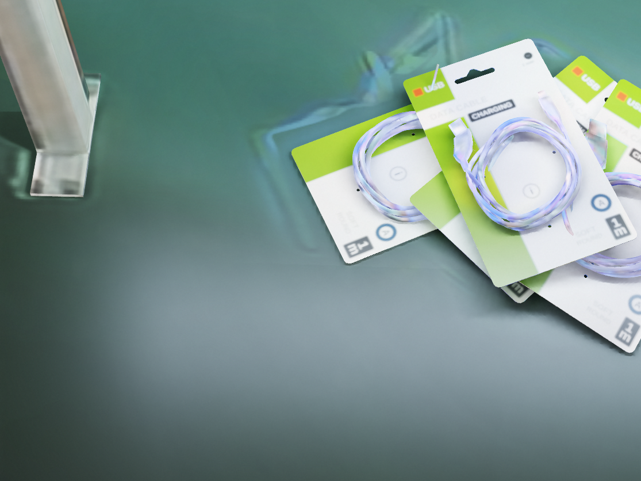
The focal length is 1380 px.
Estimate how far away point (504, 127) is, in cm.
93.3
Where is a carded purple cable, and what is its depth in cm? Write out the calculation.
Pixel: (522, 86)
Opposite edges: (450, 190), (581, 130)
Span in the image = sqrt((581 - 450)**2 + (190 - 130)**2) = 144 px
Actual span ~ 9.9 cm
Depth = focal length * actual span / span in the image = 1380 * 9.9 / 144 = 94.9 cm
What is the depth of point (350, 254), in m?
0.91
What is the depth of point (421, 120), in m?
0.96
